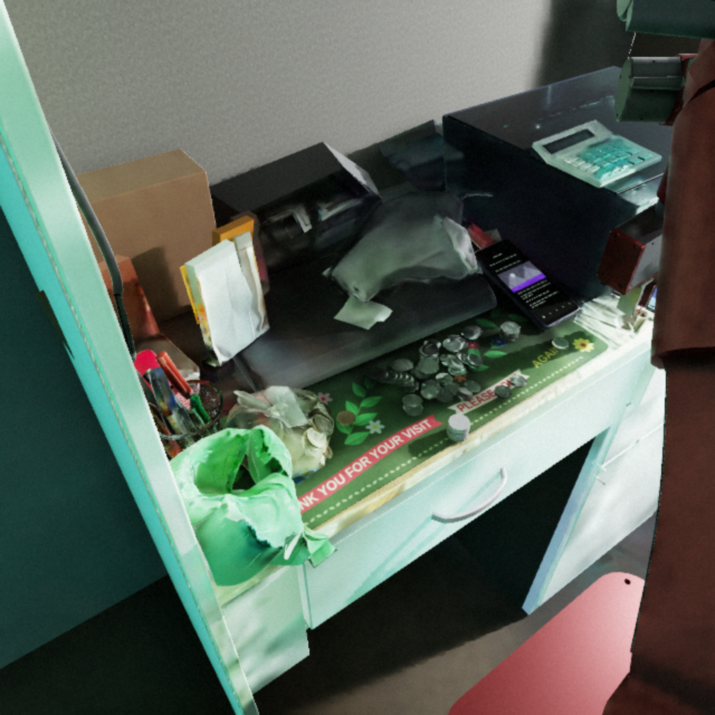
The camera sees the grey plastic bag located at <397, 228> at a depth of 894 mm.
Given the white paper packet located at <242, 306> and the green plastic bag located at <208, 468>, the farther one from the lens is the white paper packet.
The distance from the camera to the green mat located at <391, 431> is 688 mm.
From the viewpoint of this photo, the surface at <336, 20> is 889 mm away.
